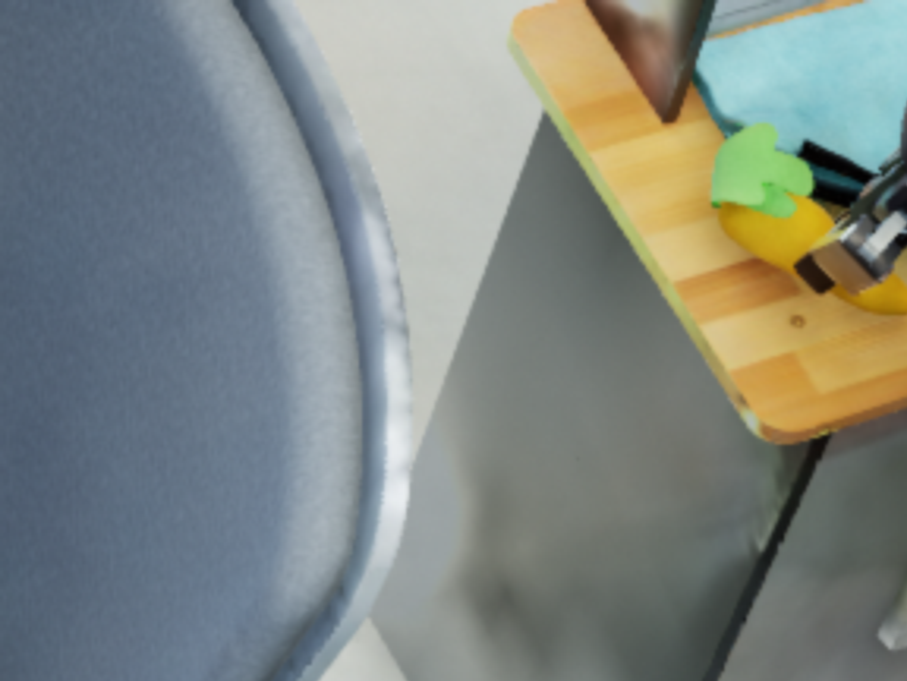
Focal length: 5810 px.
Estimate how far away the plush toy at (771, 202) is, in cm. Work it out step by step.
Actual size ≈ 5.4 cm
Opposite edges: (734, 240), (807, 167)
Size in the image = sqrt((807 - 734)^2 + (240 - 167)^2) = 103 px
Distance from the camera = focal length * actual size / size in the image = 5810 * 5.4 / 103 = 304.6 cm
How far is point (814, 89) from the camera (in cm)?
310.2
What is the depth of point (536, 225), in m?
3.220
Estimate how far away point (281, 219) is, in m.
2.400
